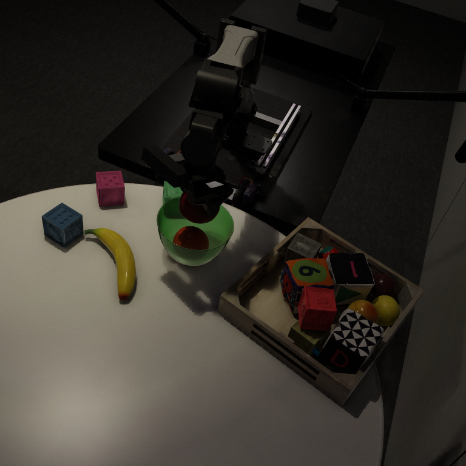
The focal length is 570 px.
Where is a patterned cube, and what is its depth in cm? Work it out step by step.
Position in the image: (343, 353)
Endpoints: (331, 367), (365, 318)
Apparent size = √((365 − 331)² + (367 − 318)²) = 60 px
Physical size ≈ 10.8 cm
Depth = focal length × physical size ÷ apparent size = 570 × 10.8 ÷ 60 = 102.6 cm
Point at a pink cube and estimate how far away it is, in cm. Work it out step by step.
Position in the image: (113, 191)
Endpoints: (109, 171), (111, 206)
Apparent size = √((111 − 109)² + (206 − 171)²) = 35 px
Physical size ≈ 7.6 cm
Depth = focal length × physical size ÷ apparent size = 570 × 7.6 ÷ 35 = 123.8 cm
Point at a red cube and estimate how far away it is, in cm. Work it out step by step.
Position in the image: (317, 307)
Endpoints: (315, 330), (319, 287)
Apparent size = √((319 − 315)² + (330 − 287)²) = 43 px
Physical size ≈ 7.5 cm
Depth = focal length × physical size ÷ apparent size = 570 × 7.5 ÷ 43 = 99.4 cm
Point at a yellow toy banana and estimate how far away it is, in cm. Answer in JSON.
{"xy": [127, 270], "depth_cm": 106.1}
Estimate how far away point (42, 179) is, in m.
2.769
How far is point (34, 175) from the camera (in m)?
2.785
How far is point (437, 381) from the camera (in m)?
1.773
